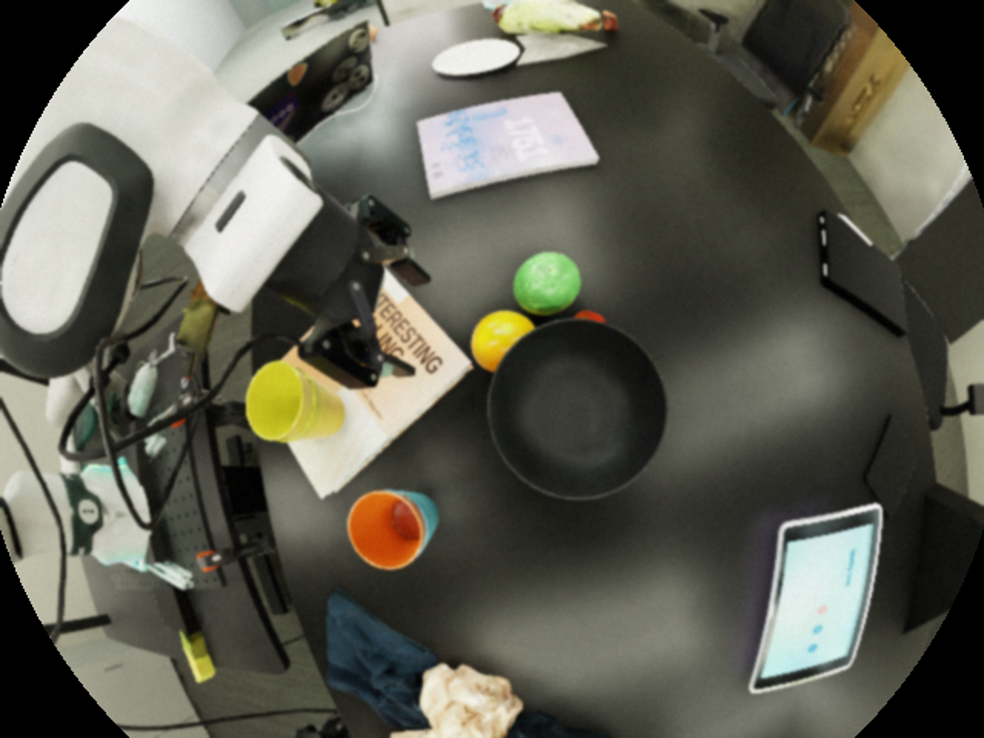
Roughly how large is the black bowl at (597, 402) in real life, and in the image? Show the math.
Real size ≈ 17.3 cm
Opposite edges: (577, 318), (577, 499)
Apparent size = 499 - 318 = 181 px
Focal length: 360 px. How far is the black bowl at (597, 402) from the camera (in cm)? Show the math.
Depth = focal length × real size / apparent size = 360 × 17.3 / 181 = 34.4 cm
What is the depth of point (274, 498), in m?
0.42
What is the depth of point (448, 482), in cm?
40.6
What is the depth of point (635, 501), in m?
0.38
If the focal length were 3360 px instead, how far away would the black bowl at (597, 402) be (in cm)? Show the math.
Depth = focal length × real size / apparent size = 3360 × 17.3 / 181 = 321.1 cm
